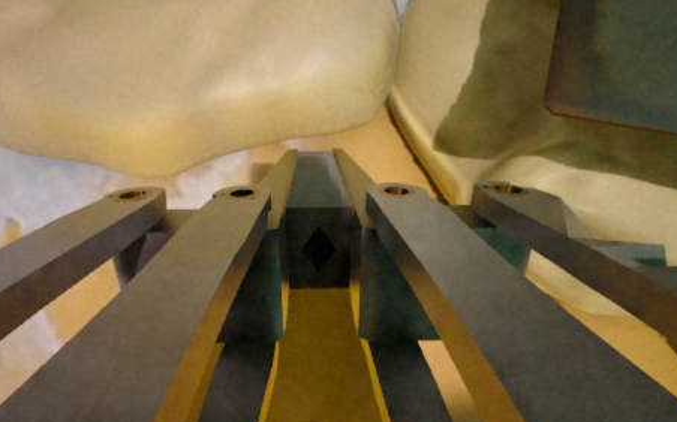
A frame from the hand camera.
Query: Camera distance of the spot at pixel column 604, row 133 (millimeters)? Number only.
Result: 99
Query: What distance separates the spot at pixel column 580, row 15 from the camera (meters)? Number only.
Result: 0.072
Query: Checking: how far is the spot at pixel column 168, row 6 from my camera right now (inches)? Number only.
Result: 4.0
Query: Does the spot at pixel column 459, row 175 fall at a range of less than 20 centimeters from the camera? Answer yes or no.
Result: Yes.
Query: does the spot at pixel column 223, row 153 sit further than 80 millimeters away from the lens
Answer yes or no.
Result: Yes.
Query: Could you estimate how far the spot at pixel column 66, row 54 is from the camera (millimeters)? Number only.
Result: 100
